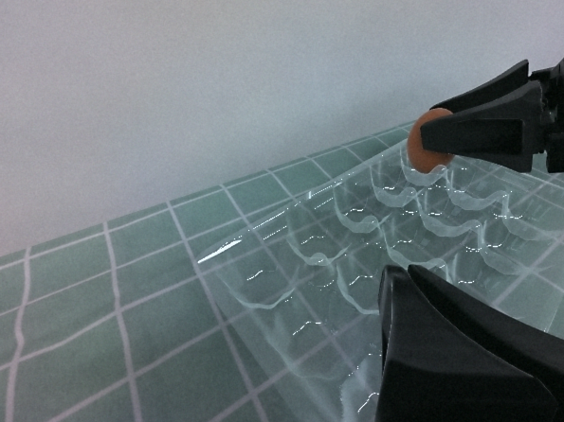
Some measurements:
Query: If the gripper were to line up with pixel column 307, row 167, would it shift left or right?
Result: left
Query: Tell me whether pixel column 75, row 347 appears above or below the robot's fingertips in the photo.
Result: below
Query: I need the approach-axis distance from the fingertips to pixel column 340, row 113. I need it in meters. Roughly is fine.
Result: 0.21 m
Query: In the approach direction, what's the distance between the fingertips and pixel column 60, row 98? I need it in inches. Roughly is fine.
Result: 3 in
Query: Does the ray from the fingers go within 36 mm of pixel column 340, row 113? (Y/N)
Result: N
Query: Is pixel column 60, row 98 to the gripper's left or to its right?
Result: left
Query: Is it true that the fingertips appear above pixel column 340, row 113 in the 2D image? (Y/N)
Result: N
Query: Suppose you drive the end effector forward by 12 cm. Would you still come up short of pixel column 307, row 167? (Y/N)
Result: Y
